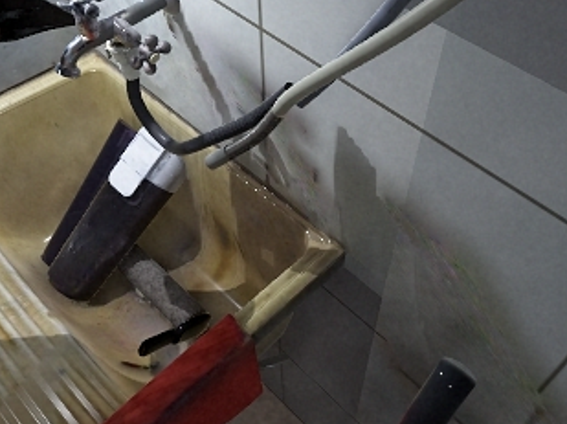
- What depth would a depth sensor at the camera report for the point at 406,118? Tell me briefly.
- Its depth is about 53 centimeters.
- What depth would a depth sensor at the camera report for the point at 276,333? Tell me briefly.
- Its depth is about 93 centimeters.
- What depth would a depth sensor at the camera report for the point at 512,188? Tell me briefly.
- Its depth is about 48 centimeters.
